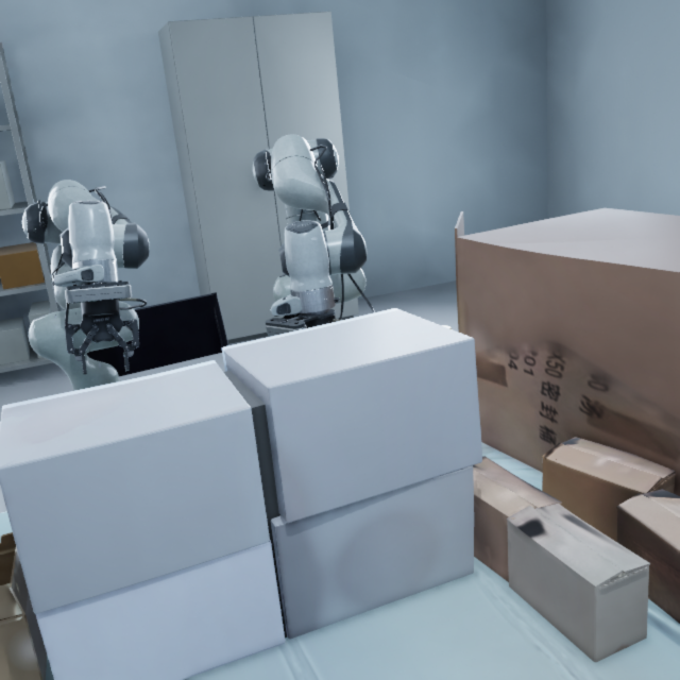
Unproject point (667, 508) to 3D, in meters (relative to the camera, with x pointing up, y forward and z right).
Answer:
(-0.271, 1.187, 0.528)

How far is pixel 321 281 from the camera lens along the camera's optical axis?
58.30 inches

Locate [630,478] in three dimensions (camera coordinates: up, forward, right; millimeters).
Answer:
(-242, 1290, 508)

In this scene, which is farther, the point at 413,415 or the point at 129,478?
the point at 413,415

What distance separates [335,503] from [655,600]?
1.778 ft

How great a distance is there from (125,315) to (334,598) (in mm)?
918

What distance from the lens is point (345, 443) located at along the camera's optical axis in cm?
111.5

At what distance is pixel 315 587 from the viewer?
46.20 inches

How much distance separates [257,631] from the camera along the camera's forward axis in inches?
45.37

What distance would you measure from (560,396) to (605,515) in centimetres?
26.4

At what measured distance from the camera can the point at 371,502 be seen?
1166 mm

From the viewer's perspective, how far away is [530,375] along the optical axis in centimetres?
155.1

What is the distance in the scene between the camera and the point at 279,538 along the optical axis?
111.8 centimetres

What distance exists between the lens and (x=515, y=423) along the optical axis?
1.64 meters

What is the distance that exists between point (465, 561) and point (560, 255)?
0.60 metres

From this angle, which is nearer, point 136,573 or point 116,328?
point 136,573

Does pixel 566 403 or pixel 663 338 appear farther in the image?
pixel 566 403
